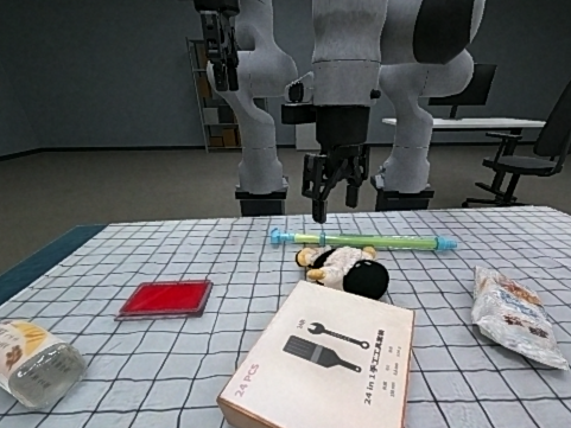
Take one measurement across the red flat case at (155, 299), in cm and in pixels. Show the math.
True size: about 13.0 cm
Edges: (125, 301), (208, 297)
Size in the image = sqrt((208 - 125)^2 + (301 - 297)^2) = 83 px
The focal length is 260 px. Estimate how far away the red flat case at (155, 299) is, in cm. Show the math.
Depth = focal length * true size / size in the image = 260 * 13.0 / 83 = 40.7 cm
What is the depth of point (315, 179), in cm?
36.0
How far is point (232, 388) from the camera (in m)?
0.259
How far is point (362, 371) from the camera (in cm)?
27.9
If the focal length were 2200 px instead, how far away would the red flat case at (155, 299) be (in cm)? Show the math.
Depth = focal length * true size / size in the image = 2200 * 13.0 / 83 = 344.6 cm
